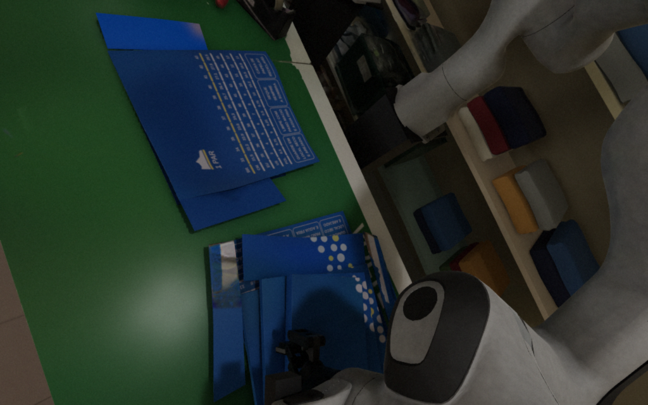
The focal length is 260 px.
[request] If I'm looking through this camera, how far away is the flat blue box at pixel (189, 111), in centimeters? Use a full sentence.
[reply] From the lens, the flat blue box at pixel (189, 111) is about 48.2 cm away.
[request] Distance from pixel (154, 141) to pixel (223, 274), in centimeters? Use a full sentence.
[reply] The real-world distance between pixel (223, 274) and pixel (154, 141) is approximately 24.3 cm.
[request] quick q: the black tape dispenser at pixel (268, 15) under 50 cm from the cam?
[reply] No
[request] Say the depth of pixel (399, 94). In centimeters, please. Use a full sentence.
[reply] From the lens, pixel (399, 94) is about 71.5 cm away.
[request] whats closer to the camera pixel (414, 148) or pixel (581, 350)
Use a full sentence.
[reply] Of pixel (414, 148) and pixel (581, 350), the lower depth value goes to pixel (581, 350).
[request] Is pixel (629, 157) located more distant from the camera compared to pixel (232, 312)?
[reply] No
